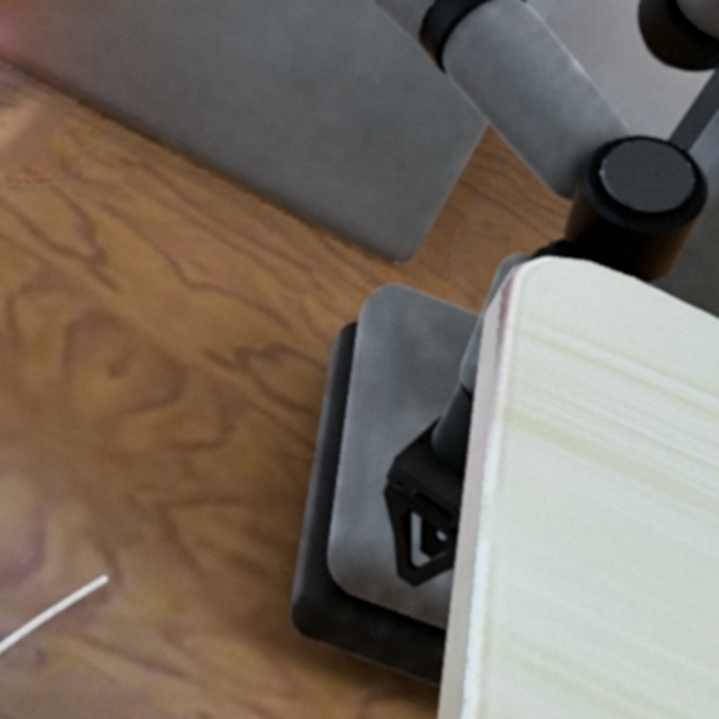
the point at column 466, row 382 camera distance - 24.1 inches.
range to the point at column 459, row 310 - 53.9 inches.
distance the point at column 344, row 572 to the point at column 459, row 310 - 17.5 inches.
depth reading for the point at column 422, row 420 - 46.2 inches.
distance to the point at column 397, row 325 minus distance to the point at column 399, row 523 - 24.9 inches.
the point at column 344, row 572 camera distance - 40.7 inches.
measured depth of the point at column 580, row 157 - 23.9 inches.
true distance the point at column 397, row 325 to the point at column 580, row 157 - 27.2 inches.
